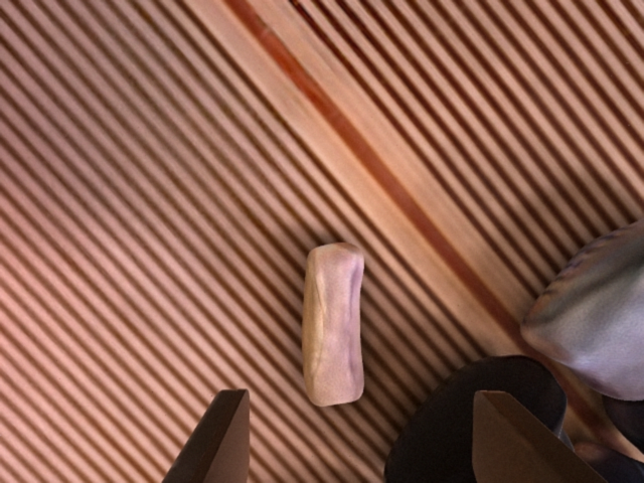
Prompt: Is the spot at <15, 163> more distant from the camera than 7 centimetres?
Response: Yes.

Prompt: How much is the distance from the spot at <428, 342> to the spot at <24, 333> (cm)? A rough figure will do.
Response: ~20 centimetres.

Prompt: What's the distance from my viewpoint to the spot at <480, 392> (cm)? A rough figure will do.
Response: ~6 centimetres.

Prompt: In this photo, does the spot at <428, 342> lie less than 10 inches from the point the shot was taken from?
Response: Yes.

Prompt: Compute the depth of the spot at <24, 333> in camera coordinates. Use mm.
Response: ~139 millimetres.

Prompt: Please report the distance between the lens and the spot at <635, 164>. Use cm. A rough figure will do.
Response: ~13 centimetres.

